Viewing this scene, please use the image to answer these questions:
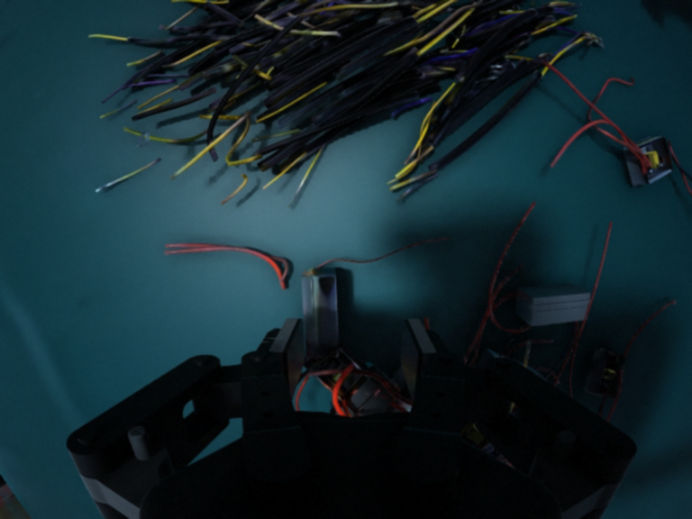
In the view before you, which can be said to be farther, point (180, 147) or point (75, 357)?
point (75, 357)

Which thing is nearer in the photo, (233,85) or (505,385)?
(505,385)

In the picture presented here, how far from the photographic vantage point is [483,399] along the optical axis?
102 mm

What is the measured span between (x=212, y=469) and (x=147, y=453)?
2.2cm

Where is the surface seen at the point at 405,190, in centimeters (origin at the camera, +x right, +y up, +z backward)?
(3.5, 4.0, -20.5)

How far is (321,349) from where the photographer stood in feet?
0.613

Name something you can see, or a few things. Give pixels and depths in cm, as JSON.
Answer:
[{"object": "grey module", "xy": [316, 318], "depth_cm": 18.4}, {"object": "open module", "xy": [603, 370], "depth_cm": 20.1}]

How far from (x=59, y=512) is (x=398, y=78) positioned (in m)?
0.610

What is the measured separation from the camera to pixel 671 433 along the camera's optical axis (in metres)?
0.244

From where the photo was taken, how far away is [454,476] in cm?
5.1

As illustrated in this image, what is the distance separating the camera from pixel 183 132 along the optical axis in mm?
199

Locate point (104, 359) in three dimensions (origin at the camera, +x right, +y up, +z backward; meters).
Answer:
(-0.191, -0.079, -0.230)

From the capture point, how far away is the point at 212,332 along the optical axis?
223mm

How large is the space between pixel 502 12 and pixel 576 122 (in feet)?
0.288

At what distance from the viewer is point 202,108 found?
19.6 cm

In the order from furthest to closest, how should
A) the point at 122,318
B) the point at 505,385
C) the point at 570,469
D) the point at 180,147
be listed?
the point at 122,318 > the point at 180,147 > the point at 505,385 > the point at 570,469

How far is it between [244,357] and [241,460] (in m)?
0.049

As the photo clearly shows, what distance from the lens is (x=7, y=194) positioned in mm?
206
